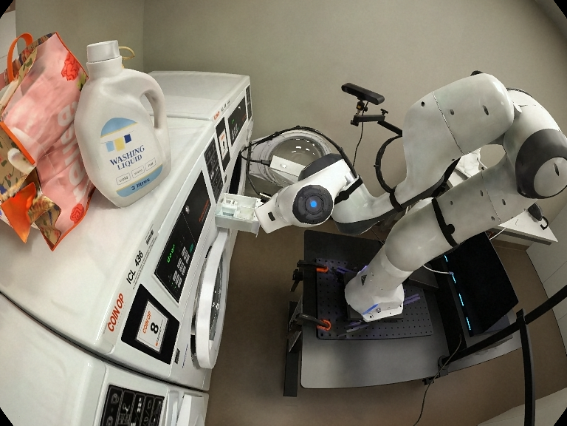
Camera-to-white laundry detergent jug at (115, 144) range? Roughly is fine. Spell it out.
Thirty-one centimetres
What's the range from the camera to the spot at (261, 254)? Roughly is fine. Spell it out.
One hundred seventy-five centimetres
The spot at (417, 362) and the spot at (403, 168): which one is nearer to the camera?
The spot at (417, 362)
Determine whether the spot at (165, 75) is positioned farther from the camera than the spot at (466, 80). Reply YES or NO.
YES
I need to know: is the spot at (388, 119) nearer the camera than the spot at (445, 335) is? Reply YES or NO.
NO
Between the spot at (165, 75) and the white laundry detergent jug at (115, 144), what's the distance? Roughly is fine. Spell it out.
One hundred eight centimetres
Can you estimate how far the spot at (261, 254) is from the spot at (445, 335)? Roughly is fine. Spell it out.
One hundred thirty-four centimetres
